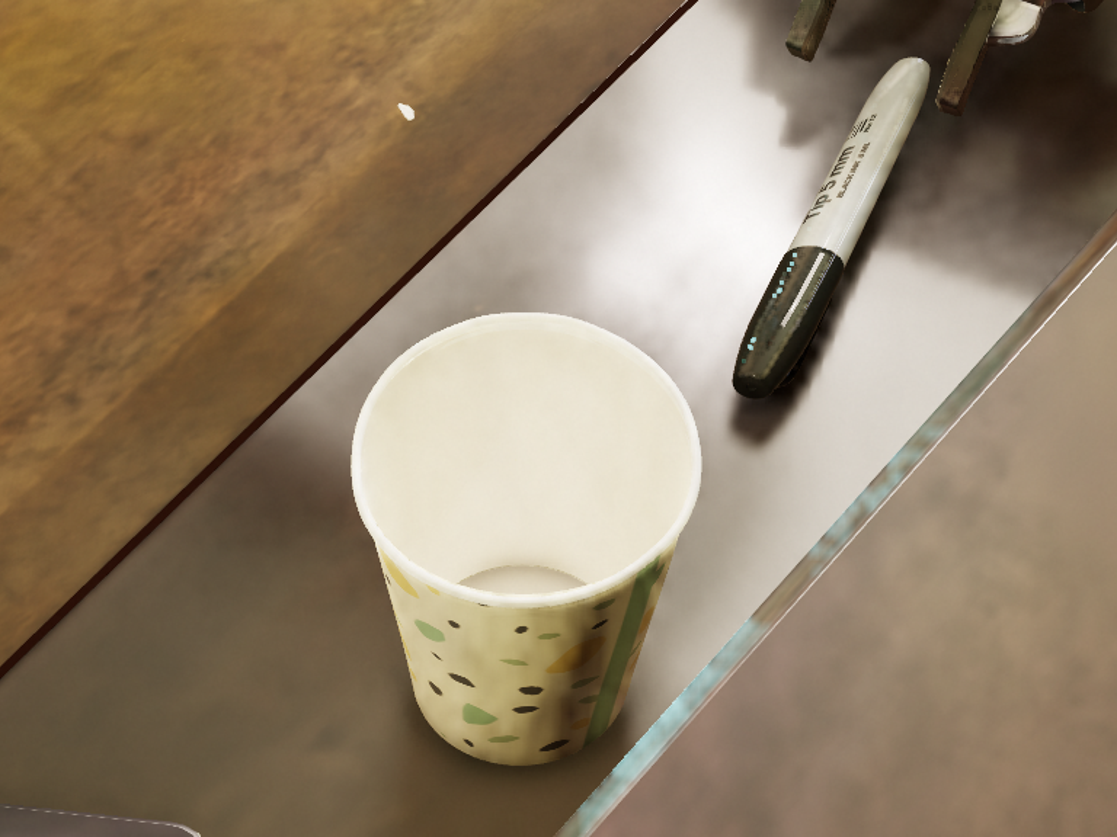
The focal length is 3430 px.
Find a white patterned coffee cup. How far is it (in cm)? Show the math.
Position in the image: (502, 491)
Edge pixels: (352, 476), (662, 586)
Span in the image = sqrt((662 - 352)^2 + (586 - 476)^2) = 329 px
Real span ≈ 8.4 cm
Depth = focal length * real span / span in the image = 3430 * 8.4 / 329 = 87.6 cm
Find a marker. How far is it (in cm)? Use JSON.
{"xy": [847, 214], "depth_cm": 102.2}
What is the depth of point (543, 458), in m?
0.93
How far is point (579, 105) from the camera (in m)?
1.07
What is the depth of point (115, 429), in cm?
100.5
